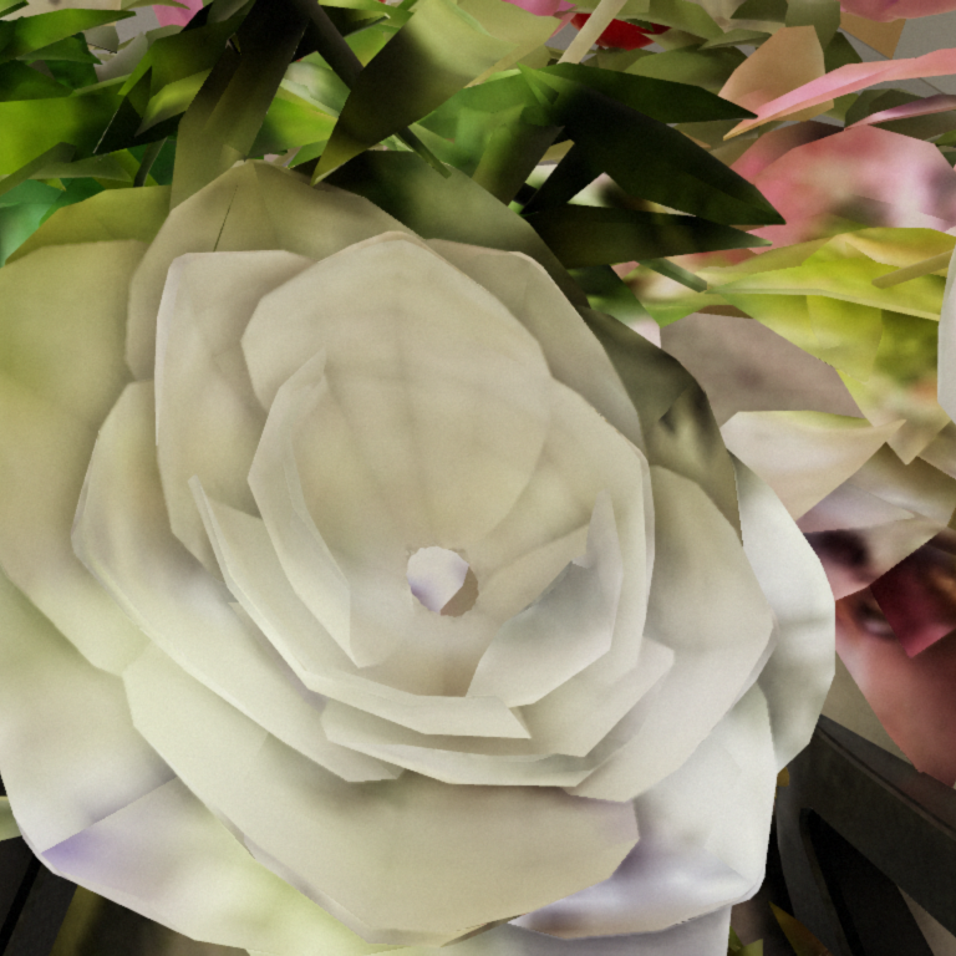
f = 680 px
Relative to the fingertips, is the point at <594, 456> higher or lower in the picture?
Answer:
Higher.
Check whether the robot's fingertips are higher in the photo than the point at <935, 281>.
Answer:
No.
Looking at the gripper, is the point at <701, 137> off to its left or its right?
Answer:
Right.
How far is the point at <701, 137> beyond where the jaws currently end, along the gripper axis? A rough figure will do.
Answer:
13 cm.
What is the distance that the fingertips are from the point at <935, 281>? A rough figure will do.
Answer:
8 cm.
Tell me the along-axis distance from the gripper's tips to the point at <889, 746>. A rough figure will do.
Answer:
1 cm.
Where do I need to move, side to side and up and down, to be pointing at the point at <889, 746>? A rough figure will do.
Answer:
Right by 7 cm, down by 1 cm.
